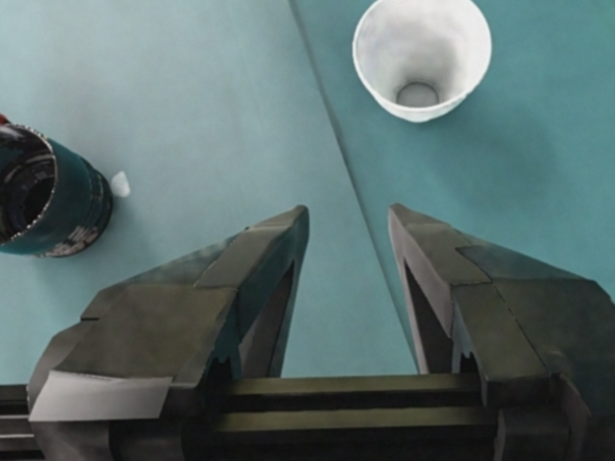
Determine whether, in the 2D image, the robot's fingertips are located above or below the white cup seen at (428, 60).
Below.
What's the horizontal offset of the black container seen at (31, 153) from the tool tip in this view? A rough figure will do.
Left: 8 inches.
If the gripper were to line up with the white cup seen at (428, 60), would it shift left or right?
Right.
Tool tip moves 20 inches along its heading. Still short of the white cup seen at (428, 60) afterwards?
No.
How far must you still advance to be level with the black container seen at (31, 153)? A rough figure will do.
Around 7 inches.
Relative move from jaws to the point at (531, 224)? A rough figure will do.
Right: 5 inches, down: 4 inches, forward: 6 inches.
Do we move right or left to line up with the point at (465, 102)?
Right.
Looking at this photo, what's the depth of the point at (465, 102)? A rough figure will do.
Around 14 inches.
